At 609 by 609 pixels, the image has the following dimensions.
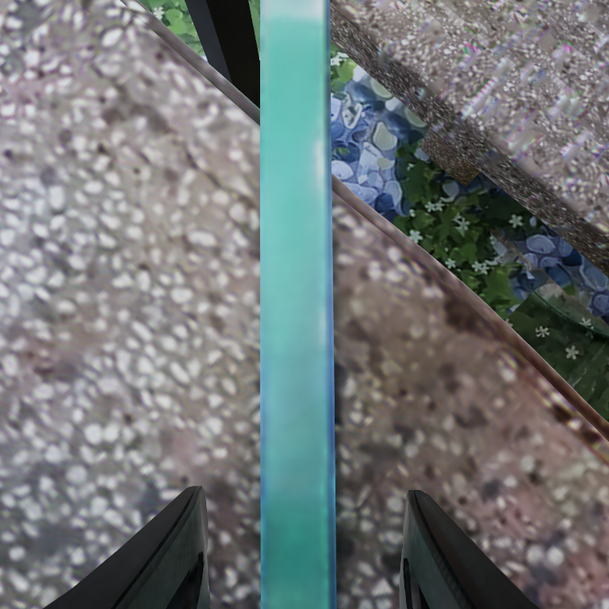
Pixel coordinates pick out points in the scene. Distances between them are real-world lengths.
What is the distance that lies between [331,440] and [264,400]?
0.057 ft

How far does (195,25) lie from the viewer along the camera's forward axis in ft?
1.45

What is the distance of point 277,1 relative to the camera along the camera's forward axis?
0.348 feet

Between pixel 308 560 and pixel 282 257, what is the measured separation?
0.222ft

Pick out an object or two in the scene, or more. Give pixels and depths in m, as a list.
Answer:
- teal green strip (296, 293): 0.101 m

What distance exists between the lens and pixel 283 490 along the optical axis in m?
0.10

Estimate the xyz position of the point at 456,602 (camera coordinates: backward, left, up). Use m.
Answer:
(-0.057, -0.019, -0.038)

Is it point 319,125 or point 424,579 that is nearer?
point 424,579

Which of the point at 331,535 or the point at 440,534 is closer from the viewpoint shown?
the point at 440,534

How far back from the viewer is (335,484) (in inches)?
3.88

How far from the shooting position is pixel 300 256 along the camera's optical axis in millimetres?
102

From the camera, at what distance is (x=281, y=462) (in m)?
0.10

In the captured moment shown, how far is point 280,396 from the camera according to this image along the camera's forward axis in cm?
10.0

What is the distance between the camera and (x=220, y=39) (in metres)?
0.42

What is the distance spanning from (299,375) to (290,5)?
0.09 m

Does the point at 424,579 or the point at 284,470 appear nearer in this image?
the point at 424,579

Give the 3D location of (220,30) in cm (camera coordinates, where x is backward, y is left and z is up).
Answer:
(-41.2, 7.9, 25.5)
